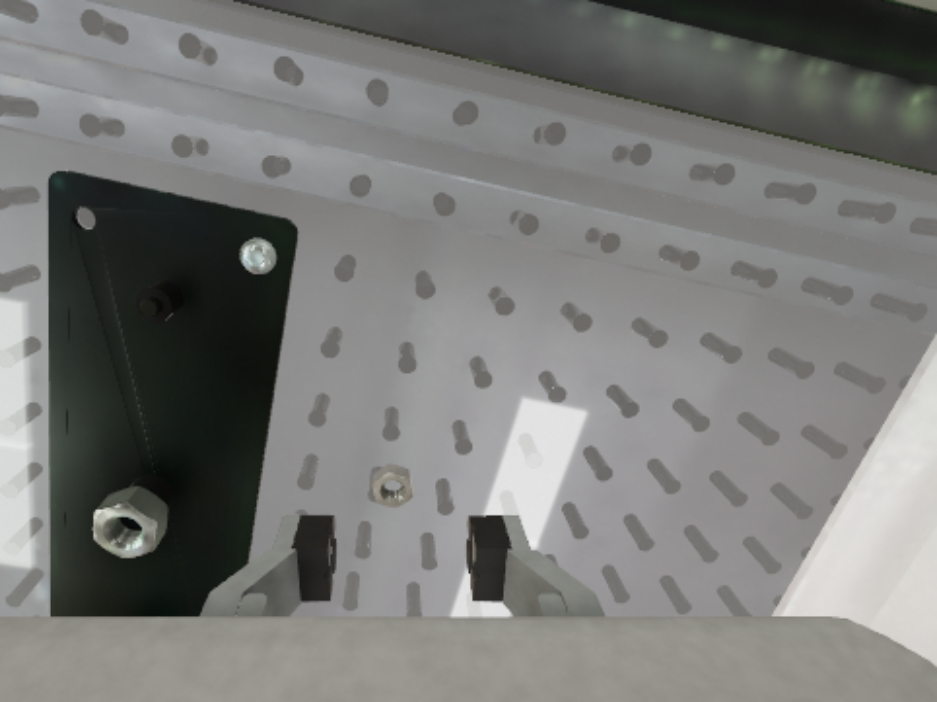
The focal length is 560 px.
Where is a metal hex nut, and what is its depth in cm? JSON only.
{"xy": [121, 502], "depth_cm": 16.8}
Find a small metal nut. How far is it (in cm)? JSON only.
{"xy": [387, 475], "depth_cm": 18.4}
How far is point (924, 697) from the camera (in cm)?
9.6
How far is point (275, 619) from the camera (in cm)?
11.3
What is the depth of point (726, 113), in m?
0.202
